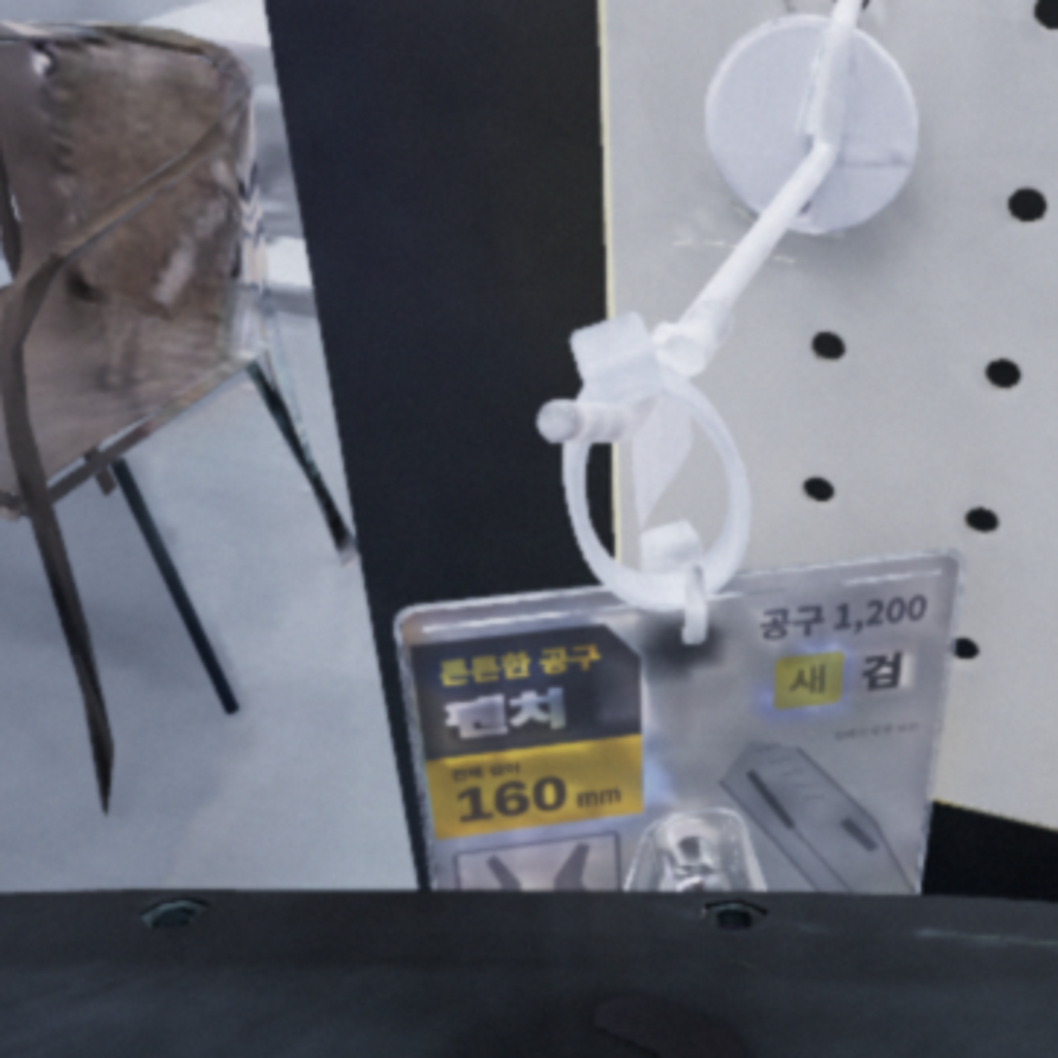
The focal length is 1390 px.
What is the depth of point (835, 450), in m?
0.242
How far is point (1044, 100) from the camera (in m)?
0.200
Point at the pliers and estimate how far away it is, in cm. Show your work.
Position in the image: (750, 712)
Opposite edges: (472, 599), (961, 606)
Span in the image = √((961 − 472)² + (606 − 599)²) = 489 px
Actual span ≈ 6.2 cm
Depth = focal length × actual span ÷ span in the image = 1390 × 6.2 ÷ 489 = 17.6 cm
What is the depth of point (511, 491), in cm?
36.4
